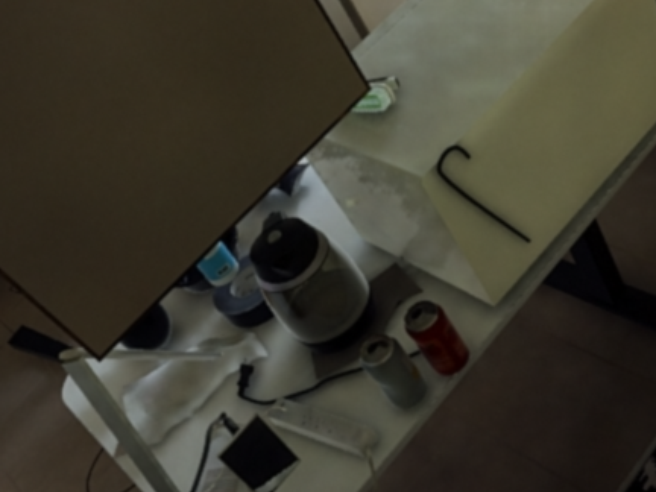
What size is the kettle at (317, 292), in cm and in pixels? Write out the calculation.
Real size ≈ 24.0 cm
Endpoints: (261, 229), (356, 336)
Size in the image = √((356 - 261)² + (336 - 229)²) = 143 px
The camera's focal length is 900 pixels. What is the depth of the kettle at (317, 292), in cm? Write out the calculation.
Distance from the camera = focal length × real size / size in the image = 900 × 24.0 / 143 = 151.0 cm
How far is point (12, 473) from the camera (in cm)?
291.5
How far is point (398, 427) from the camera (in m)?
1.379
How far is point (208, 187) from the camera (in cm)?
102.0
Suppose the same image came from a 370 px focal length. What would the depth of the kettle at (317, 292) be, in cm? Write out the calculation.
Distance from the camera = focal length × real size / size in the image = 370 × 24.0 / 143 = 62.1 cm
